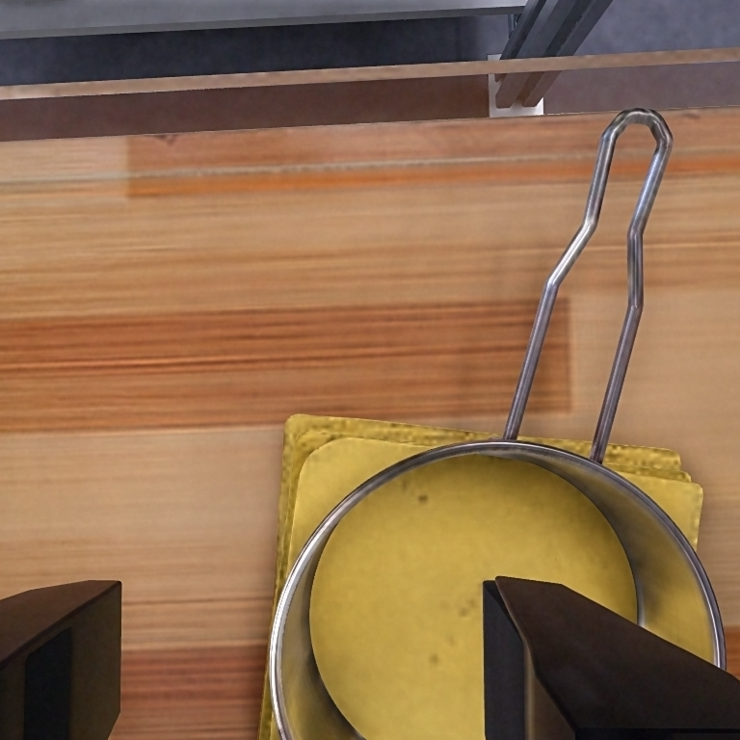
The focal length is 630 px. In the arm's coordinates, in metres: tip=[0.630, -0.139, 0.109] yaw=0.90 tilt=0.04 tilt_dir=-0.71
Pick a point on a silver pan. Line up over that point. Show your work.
Silver pan: at (684, 618)
Spot straight below the gripper: (318, 544)
Offset right in the picture ≈ 0.085 m
Offset up in the picture ≈ -0.020 m
Picture right, in the arm's axes = (cos(yaw), sin(yaw)) = (cos(0.90), sin(0.90)) = (0.622, 0.783)
Picture up, in the arm's axes = (-sin(yaw), cos(yaw)) = (-0.783, 0.622)
Move = offset right * picture right + offset up * picture up = 0.085 * (0.622, 0.783) + (-0.020) * (-0.783, 0.622) = (0.069, 0.054) m
Goal = tip + move = (0.630, -0.139) + (0.069, 0.054) = (0.699, -0.085) m
Distance to move = sqrt(0.069^2 + 0.054^2) = 0.088 m
Lined up before moving (within 0.02 m)? 0.088 >= 0.02, so no
